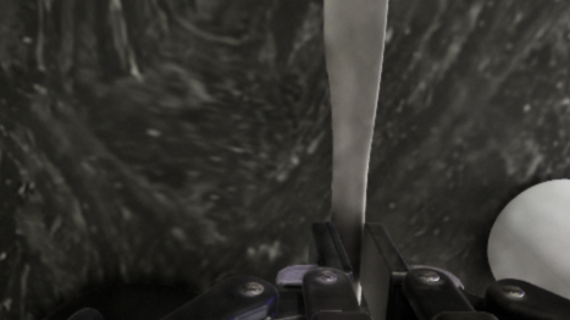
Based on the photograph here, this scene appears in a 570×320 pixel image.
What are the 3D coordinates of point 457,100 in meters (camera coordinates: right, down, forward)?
(0.078, -0.027, 0.236)

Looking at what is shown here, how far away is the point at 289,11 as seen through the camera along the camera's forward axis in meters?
0.220

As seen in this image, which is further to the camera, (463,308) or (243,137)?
(243,137)

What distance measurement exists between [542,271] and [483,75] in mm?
87

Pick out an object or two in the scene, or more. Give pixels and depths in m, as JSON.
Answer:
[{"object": "silver butter knife", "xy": [360, 20], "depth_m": 0.152}]

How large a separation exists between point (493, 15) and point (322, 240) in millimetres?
138

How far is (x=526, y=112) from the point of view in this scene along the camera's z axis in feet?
0.788

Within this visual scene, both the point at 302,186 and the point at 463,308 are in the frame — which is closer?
the point at 463,308

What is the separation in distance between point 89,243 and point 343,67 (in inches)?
6.21

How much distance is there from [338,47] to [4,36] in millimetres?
149

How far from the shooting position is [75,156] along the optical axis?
9.15 inches

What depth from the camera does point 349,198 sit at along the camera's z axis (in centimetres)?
16.4

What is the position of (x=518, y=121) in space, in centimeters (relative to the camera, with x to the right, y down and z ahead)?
(10.7, -1.8, 24.1)

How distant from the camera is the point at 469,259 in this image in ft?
0.853

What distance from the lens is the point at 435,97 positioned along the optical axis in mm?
235

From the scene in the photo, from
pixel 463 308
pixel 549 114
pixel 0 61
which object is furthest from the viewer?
pixel 549 114

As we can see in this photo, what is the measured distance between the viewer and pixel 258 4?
0.219 meters

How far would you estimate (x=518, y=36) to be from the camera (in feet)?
0.754
